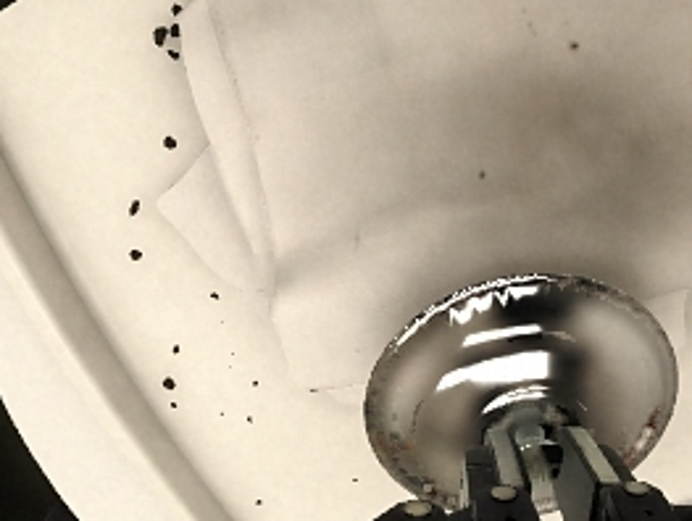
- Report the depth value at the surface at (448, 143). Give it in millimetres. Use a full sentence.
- The camera depth at the surface at (448, 143) is 186 mm.
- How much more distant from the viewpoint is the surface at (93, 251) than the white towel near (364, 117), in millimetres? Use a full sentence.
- The depth of the surface at (93, 251) minus the depth of the white towel near (364, 117) comes out to 53 mm.
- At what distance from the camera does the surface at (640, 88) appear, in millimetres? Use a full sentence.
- The surface at (640, 88) lies at roughly 161 mm from the camera.
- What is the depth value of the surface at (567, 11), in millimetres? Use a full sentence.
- The camera is separated from the surface at (567, 11) by 157 mm.
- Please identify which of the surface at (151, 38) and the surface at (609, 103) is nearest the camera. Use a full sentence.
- Out of the surface at (151, 38) and the surface at (609, 103), closest to the camera is the surface at (609, 103).
